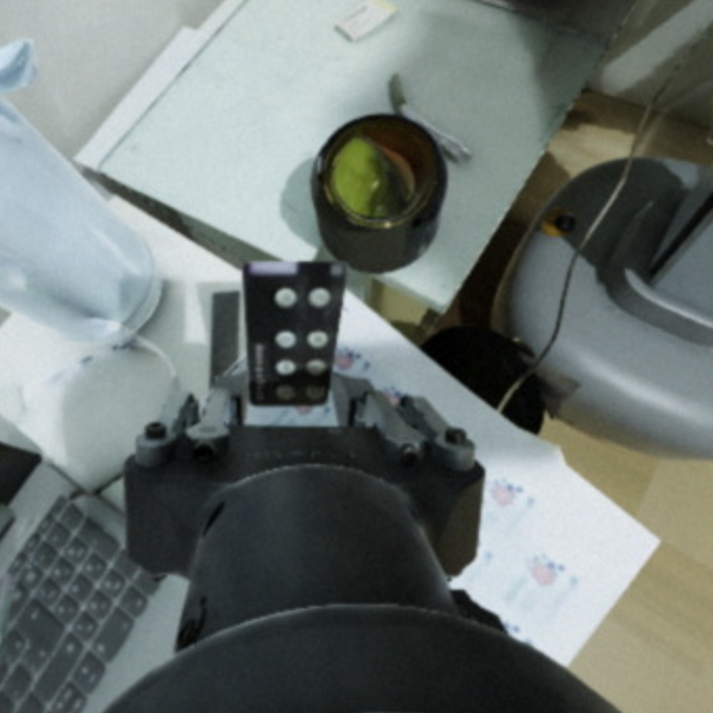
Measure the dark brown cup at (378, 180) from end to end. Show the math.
Physical span: about 12.3 cm
Endpoints: (378, 112), (378, 273)
Span in pixels = 273 - 112 = 161 px
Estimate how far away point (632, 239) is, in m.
0.82
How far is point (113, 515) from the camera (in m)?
0.36
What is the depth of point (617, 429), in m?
0.88
